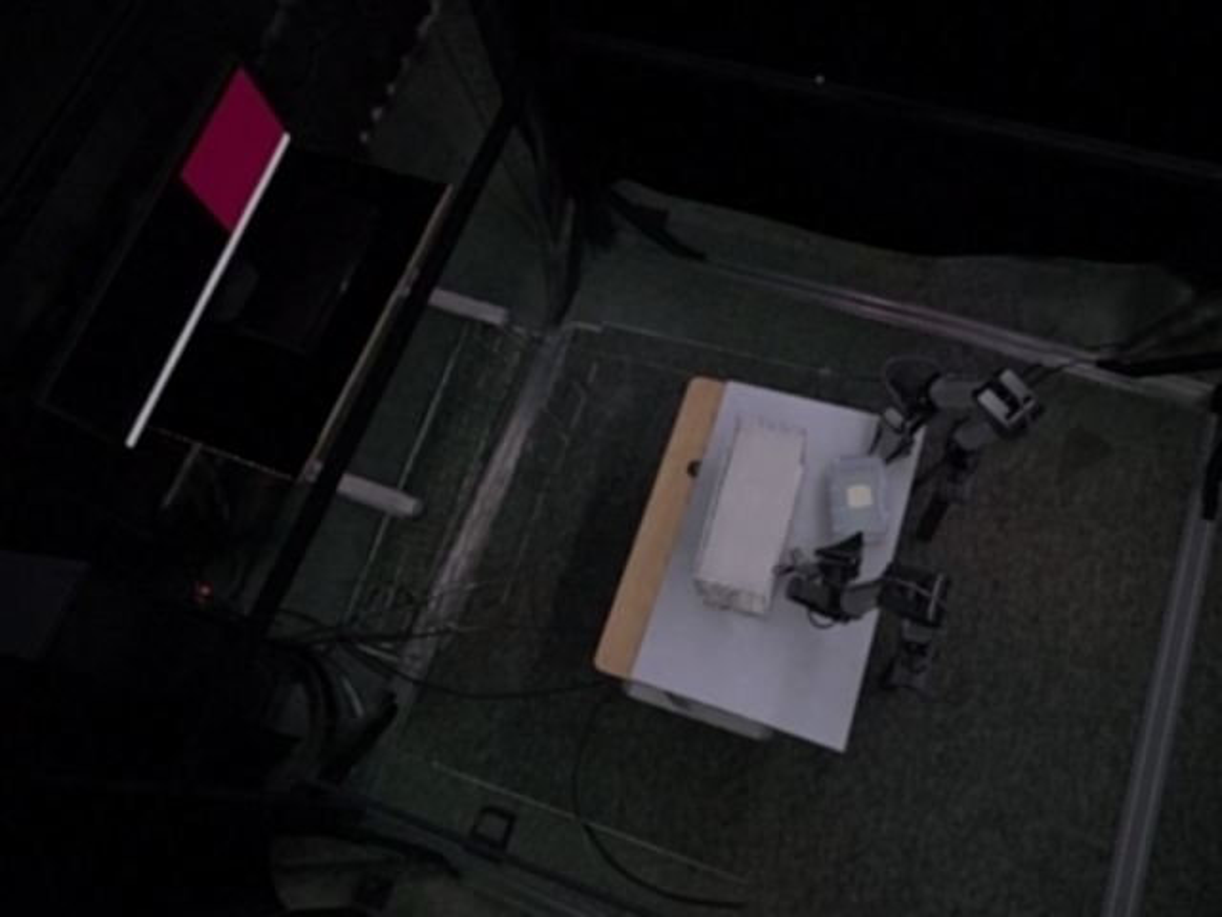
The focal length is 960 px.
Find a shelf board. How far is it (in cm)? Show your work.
Location: (770, 482)
Edges: (718, 499), (784, 517)
Size in the image = sqrt((784 - 718)**2 + (517 - 499)**2) = 68 px
Real size ~ 15.2 cm
Depth = focal length * real size / size in the image = 960 * 15.2 / 68 = 214.6 cm
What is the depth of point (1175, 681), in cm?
261.1
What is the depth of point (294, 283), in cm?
260.0
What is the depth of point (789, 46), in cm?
257.8
